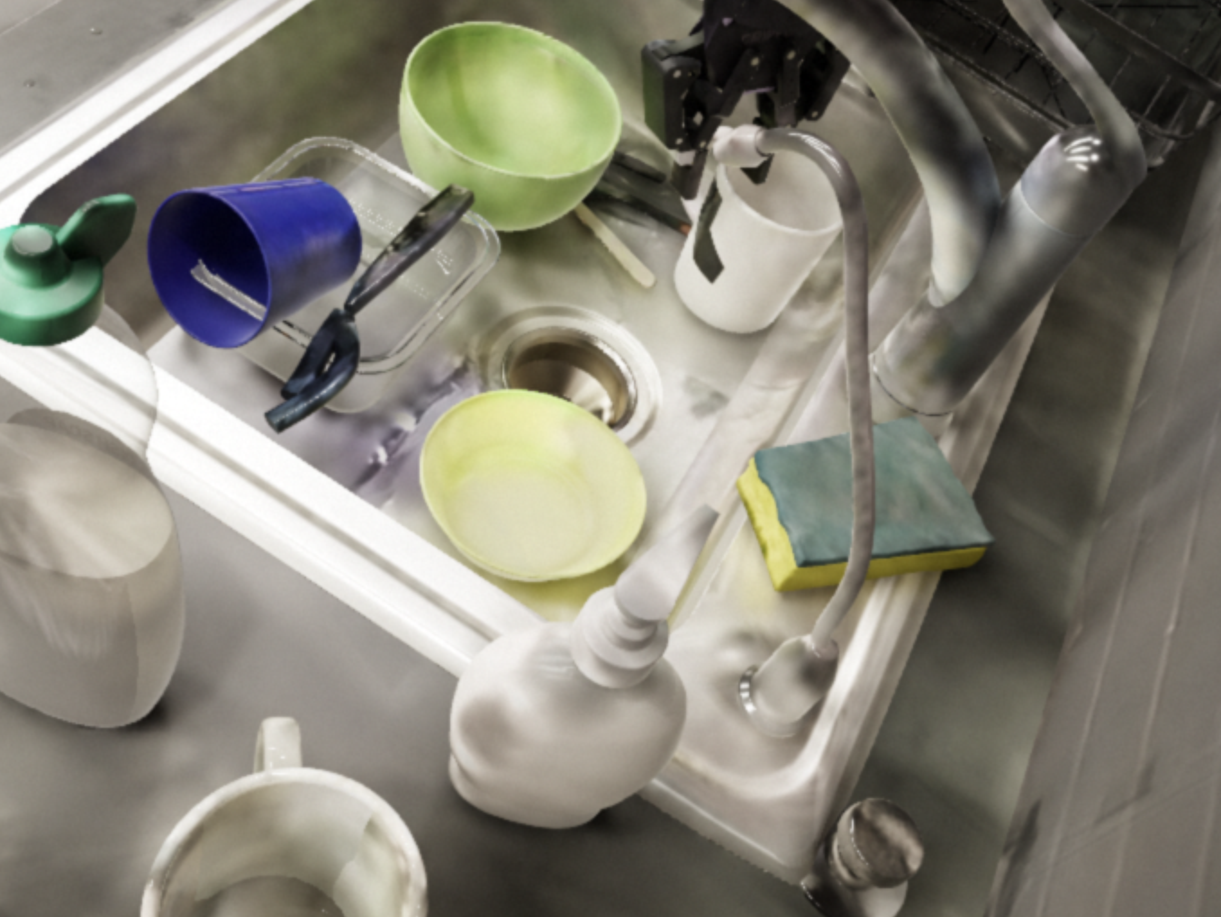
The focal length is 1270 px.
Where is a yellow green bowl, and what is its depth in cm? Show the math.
Location: (512, 478)
Endpoints: (421, 485), (644, 485)
Size in pixels = 644 - 421 = 223 px
Real size ~ 12.5 cm
Distance from the camera = focal length * real size / size in pixels = 1270 * 12.5 / 223 = 71.2 cm
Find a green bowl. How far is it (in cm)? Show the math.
Location: (492, 89)
Endpoints: (408, 56), (597, 181)
Size in pixels = sqrt((597 - 408)**2 + (181 - 56)**2) = 227 px
Real size ~ 14.5 cm
Distance from the camera = focal length * real size / size in pixels = 1270 * 14.5 / 227 = 81.1 cm
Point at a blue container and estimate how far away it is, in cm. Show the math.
Location: (314, 247)
Endpoints: (151, 274), (361, 253)
Size in pixels = sqrt((361 - 151)**2 + (274 - 253)**2) = 211 px
Real size ~ 11.1 cm
Distance from the camera = focal length * real size / size in pixels = 1270 * 11.1 / 211 = 66.8 cm
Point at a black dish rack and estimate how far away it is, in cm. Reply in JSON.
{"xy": [1158, 74], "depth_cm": 93.2}
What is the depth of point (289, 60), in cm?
75.6
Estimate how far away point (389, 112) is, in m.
0.89
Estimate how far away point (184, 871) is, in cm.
38.7
